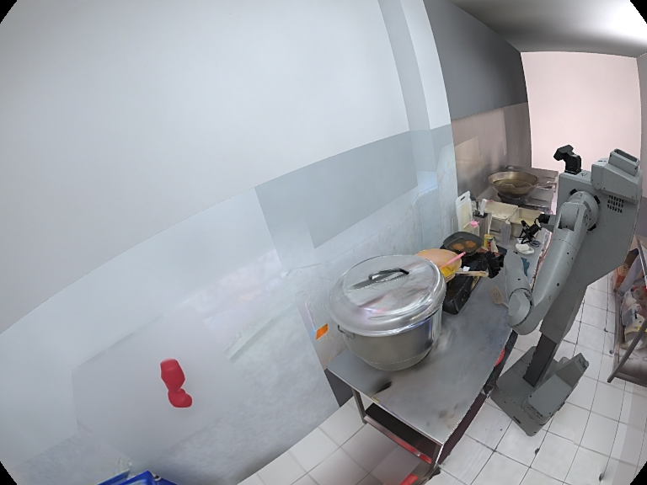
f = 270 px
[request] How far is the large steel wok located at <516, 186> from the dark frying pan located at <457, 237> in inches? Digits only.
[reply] 42.9
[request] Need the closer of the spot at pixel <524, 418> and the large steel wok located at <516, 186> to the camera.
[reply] spot at pixel <524, 418>
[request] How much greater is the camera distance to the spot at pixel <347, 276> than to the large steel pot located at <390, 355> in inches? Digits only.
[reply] 8.1
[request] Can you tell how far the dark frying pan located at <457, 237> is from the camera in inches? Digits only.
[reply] 68.7
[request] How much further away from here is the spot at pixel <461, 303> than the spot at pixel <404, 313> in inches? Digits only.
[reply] 16.2
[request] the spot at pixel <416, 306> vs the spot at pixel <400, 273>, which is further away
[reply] spot at pixel <400, 273>
